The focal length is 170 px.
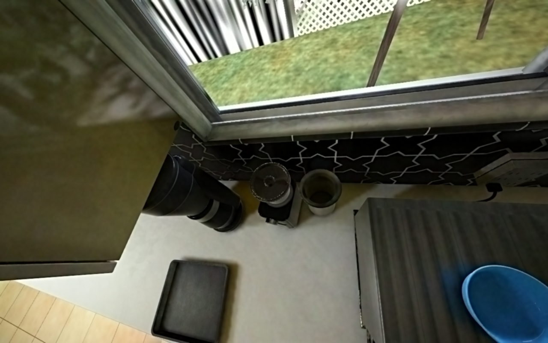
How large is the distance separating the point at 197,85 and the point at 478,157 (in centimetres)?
75.3

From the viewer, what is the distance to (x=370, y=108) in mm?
421

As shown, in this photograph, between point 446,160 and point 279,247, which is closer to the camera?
point 446,160

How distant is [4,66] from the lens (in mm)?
205

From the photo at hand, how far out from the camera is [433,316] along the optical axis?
303mm

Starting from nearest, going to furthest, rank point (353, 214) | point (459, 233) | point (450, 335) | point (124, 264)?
1. point (450, 335)
2. point (459, 233)
3. point (353, 214)
4. point (124, 264)

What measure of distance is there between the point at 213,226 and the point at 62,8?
61.0 centimetres

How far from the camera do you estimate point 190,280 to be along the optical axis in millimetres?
699

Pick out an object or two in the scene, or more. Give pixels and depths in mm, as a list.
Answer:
- metal canister (322,201): 688 mm
- coffee grinder (278,201): 514 mm
- baking tray (204,294): 662 mm

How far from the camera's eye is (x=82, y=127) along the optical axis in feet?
0.887

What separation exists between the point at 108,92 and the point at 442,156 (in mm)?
771

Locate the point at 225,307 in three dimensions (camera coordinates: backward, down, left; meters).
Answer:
(-0.624, 0.499, 0.177)

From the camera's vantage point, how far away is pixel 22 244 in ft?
0.712

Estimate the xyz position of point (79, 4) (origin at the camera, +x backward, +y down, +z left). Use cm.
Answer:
(-26.5, -26.0, 30.3)

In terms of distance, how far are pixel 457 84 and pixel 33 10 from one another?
71.1cm

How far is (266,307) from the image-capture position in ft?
1.938

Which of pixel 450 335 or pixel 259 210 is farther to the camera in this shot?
pixel 259 210

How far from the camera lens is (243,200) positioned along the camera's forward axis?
0.796 meters
